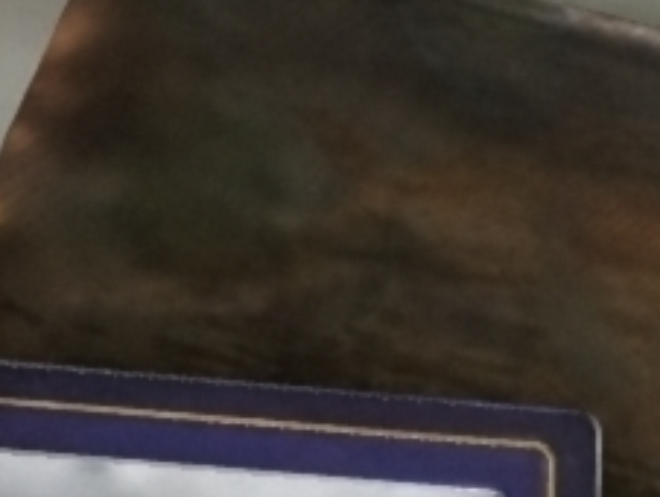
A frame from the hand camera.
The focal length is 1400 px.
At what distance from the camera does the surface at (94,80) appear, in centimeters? The camera is 31.9cm from the surface at (94,80).
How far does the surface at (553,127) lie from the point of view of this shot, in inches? 12.3in.
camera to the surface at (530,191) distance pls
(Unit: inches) The camera is 12.0in from the surface at (530,191).
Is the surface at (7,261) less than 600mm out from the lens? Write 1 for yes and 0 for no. 1
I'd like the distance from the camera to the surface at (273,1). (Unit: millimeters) It's 327mm away.
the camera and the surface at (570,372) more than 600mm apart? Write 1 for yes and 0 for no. 0
